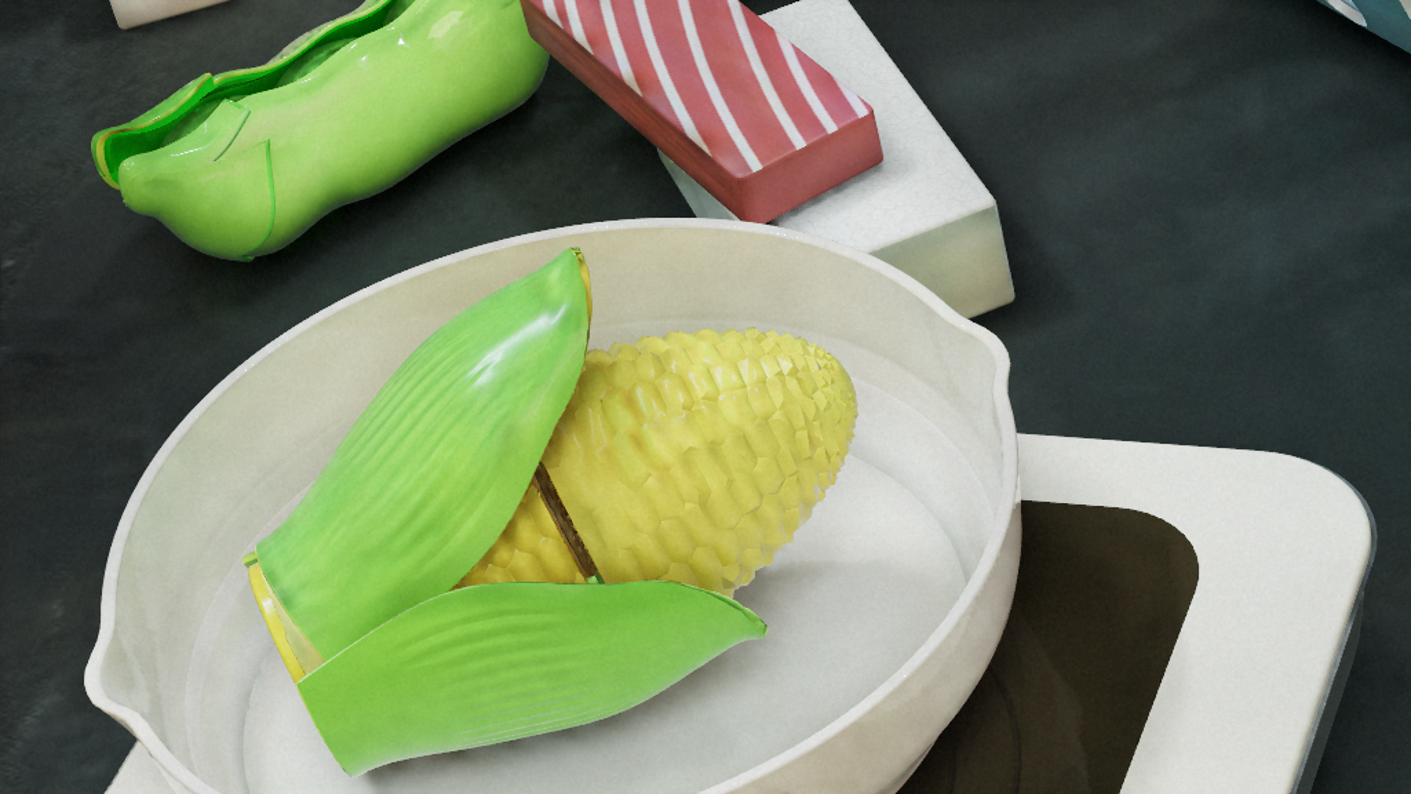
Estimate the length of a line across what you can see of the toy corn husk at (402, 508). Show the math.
Physical size ≈ 5.7 cm
Opposite edges: (302, 635), (589, 276)
Size in pixels = √((589 - 302)² + (635 - 276)²) = 460 px
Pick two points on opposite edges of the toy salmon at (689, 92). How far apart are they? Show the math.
Physical size ≈ 2.7 cm
Opposite edges: (649, 140), (757, 15)
Size in pixels = √((757 - 649)² + (140 - 15)²) = 165 px
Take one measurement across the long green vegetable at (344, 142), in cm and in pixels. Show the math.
Physical size ≈ 2.4 cm
Opposite edges: (305, 74), (374, 195)
Size in pixels = √((374 - 305)² + (195 - 74)²) = 139 px
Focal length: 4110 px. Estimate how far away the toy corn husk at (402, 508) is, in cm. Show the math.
Depth = focal length × physical size / size in pixels = 4110 × 5.7 / 460 = 50.9 cm
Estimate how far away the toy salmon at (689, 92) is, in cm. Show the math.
Depth = focal length × physical size / size in pixels = 4110 × 2.7 / 165 = 67.3 cm
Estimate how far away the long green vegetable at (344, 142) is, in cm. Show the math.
Depth = focal length × physical size / size in pixels = 4110 × 2.4 / 139 = 71.0 cm
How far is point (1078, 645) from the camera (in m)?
0.523
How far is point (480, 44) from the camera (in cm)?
68.6
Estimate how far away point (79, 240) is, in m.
0.703
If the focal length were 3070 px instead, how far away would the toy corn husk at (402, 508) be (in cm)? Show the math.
Depth = focal length × physical size / size in pixels = 3070 × 5.7 / 460 = 38.0 cm
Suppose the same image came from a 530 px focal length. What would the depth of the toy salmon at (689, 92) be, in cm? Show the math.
Depth = focal length × physical size / size in pixels = 530 × 2.7 / 165 = 8.7 cm
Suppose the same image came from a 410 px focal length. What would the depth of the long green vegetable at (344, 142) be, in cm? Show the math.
Depth = focal length × physical size / size in pixels = 410 × 2.4 / 139 = 7.1 cm
